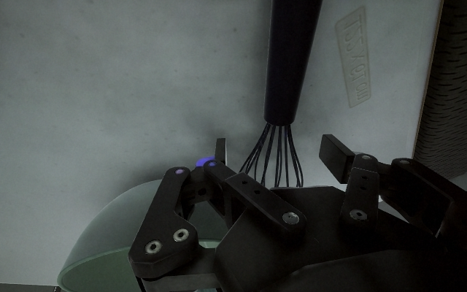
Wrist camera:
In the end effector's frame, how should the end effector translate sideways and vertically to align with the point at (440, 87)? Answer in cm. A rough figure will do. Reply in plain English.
The in-plane displacement from the gripper axis to the point at (440, 87) amounts to 24 centimeters right and 3 centimeters up.
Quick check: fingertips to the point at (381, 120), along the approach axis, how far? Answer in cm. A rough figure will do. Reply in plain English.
Counting only the direction the gripper points, the point at (381, 120) is ahead of the jaw tips by 2 centimeters.
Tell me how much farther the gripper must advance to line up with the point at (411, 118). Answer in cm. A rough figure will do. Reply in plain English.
Projected onto the approach axis, the distance from the fingertips to the point at (411, 118) comes to 3 centimeters.
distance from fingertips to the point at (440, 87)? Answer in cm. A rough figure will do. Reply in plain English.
The straight-line distance between the gripper tips and the point at (440, 87) is 26 centimeters.
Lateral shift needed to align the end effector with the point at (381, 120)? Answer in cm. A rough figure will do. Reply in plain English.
Compared with the fingertips, the point at (381, 120) sits off to the side by 11 centimeters right.
